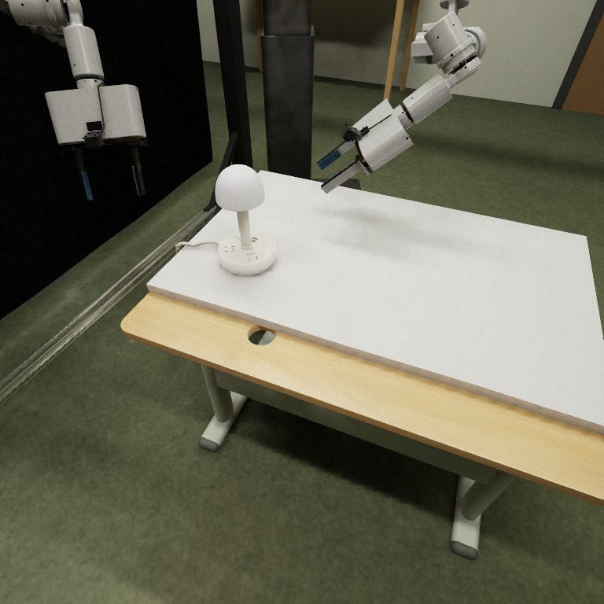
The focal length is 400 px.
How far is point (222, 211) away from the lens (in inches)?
37.71

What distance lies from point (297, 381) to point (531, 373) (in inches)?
14.50

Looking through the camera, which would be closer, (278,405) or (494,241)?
(494,241)

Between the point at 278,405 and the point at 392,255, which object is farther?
the point at 278,405

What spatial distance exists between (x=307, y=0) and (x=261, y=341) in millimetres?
981

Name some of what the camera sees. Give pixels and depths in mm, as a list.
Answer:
- white table lamp (248,192): 687 mm

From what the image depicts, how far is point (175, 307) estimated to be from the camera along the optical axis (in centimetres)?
76.4

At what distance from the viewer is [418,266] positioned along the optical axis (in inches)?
32.33

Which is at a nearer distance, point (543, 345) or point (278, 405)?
point (543, 345)

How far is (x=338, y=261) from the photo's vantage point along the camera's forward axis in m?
0.83

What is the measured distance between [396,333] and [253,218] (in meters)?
0.45

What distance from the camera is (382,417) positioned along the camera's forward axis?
605 millimetres

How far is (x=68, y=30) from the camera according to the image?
0.70m

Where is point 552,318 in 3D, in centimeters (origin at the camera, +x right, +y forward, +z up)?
(44.6, 72.0, -3.0)

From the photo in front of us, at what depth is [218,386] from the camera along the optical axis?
1058 mm

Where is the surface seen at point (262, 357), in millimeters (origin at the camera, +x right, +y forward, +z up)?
(-67, 682, -93)

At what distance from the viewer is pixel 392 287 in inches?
30.53

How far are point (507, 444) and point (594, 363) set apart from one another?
8.62 inches
